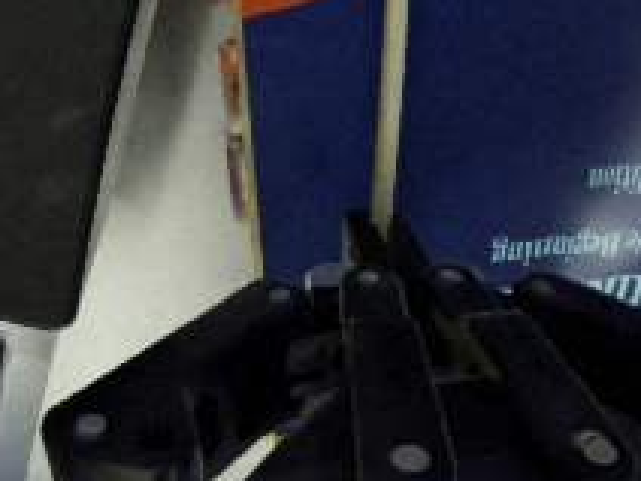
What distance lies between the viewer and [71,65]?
0.468 ft

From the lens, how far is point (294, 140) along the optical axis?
7.26 inches

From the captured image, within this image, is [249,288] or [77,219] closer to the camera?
[249,288]

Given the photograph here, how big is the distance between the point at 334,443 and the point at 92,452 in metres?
0.034

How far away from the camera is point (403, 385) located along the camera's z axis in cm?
9.2

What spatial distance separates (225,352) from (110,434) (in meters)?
0.027

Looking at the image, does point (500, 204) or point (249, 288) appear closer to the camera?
point (249, 288)

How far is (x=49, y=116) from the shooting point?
148mm

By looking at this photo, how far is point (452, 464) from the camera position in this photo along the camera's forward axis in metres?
0.077

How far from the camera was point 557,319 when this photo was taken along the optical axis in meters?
0.124

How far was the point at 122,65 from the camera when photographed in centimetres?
14.6

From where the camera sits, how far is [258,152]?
18.5 cm

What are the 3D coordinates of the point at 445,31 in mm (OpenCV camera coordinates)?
(34, -56, 172)

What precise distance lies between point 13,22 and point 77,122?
29mm

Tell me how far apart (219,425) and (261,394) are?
0.76 inches

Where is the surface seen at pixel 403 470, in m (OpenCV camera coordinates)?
(0.010, 0.027, 0.076)
